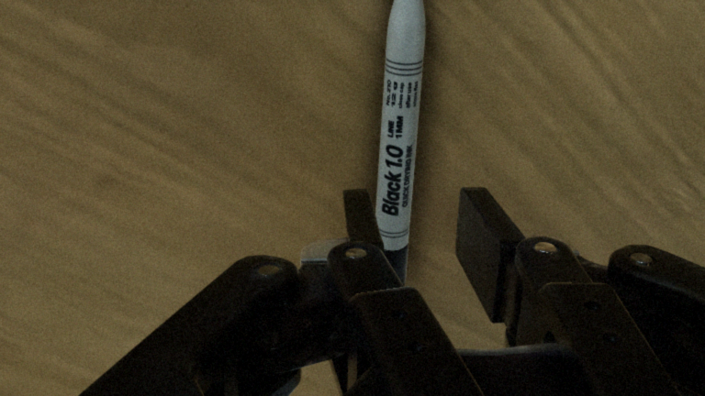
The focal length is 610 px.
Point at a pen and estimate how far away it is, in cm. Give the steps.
Location: (394, 116)
Edge pixels: (381, 123), (417, 125)
Size in the image = sqrt((417 - 381)**2 + (125 - 123)**2) = 36 px
Actual size ~ 1.1 cm
Depth = focal length * actual size / size in the image = 610 * 1.1 / 36 = 18.6 cm
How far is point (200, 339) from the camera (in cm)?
9.9
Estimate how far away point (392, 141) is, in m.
0.186
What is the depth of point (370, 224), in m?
0.148
